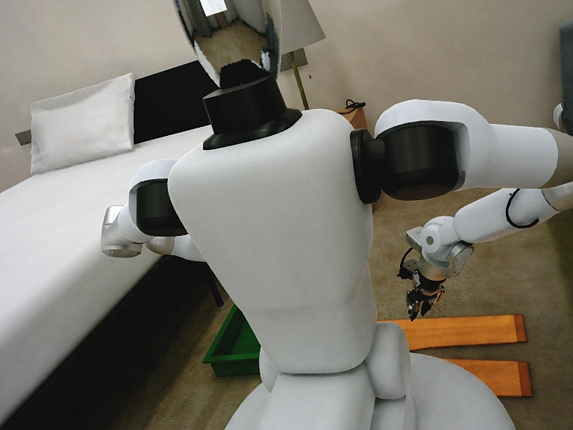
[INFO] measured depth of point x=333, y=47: 234 centimeters.
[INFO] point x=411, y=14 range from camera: 217 centimeters.
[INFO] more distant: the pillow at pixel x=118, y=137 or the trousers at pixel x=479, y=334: The pillow.
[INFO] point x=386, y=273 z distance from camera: 175 centimeters.
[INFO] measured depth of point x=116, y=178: 207 centimeters.
